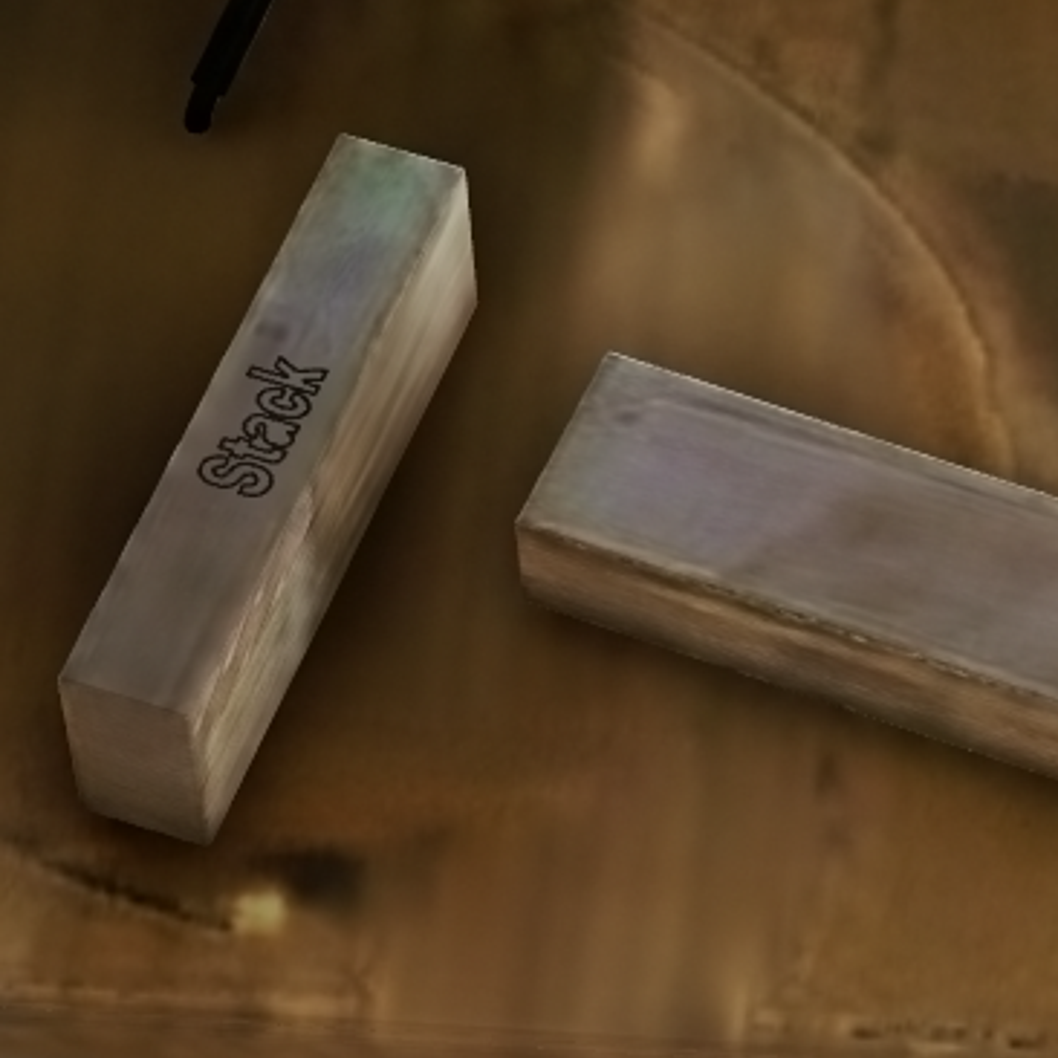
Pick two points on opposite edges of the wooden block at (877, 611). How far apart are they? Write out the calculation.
Physical size ≈ 2.8 cm
Edge pixels: (845, 707), (929, 457)
Size in pixels = √((929 - 845)² + (707 - 457)²) = 264 px
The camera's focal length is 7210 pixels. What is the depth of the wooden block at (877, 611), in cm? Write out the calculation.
Distance = focal length · physical size / size in pixels = 7210 · 2.8 / 264 = 76.5 cm
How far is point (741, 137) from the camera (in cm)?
80.5
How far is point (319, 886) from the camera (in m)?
0.747
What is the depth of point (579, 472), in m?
0.760
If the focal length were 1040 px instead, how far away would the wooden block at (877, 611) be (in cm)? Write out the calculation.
Distance = focal length · physical size / size in pixels = 1040 · 2.8 / 264 = 11.0 cm
